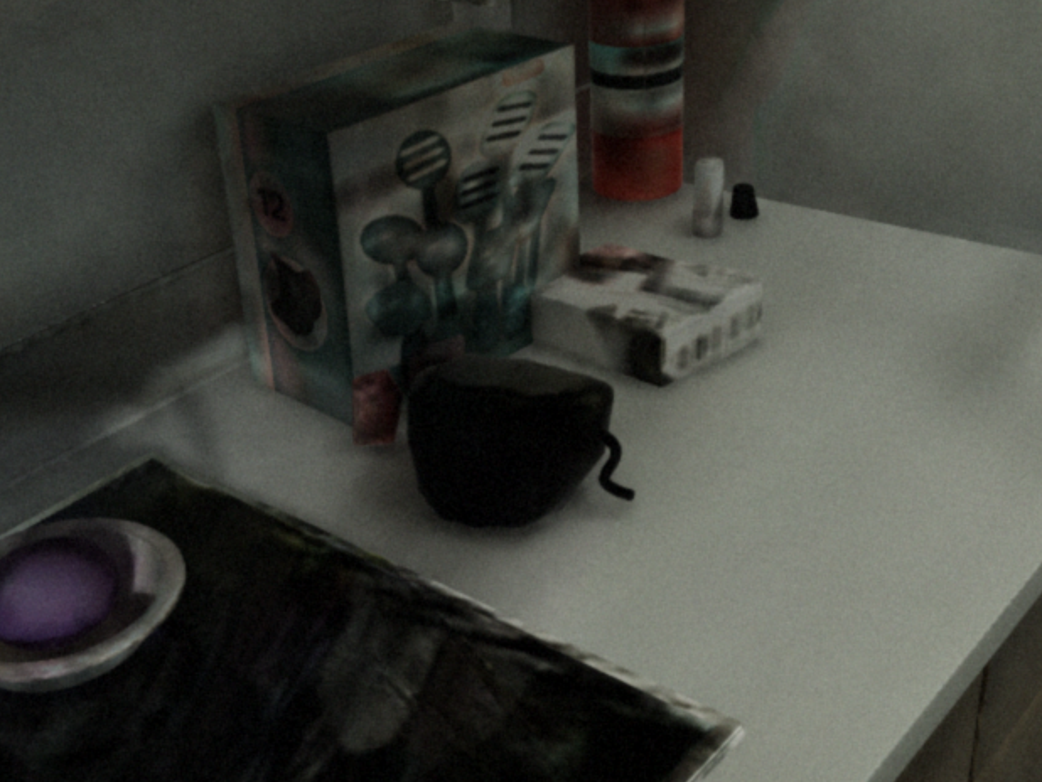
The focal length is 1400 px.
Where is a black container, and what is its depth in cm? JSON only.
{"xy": [472, 445], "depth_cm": 91.6}
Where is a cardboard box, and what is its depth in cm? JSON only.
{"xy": [324, 204], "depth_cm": 99.5}
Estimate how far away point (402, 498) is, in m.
0.984
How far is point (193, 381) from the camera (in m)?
1.156
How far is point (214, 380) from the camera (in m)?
1.168
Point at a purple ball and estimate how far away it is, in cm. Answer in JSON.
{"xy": [53, 577], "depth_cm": 82.6}
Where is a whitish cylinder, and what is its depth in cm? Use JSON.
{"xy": [710, 179], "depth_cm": 130.5}
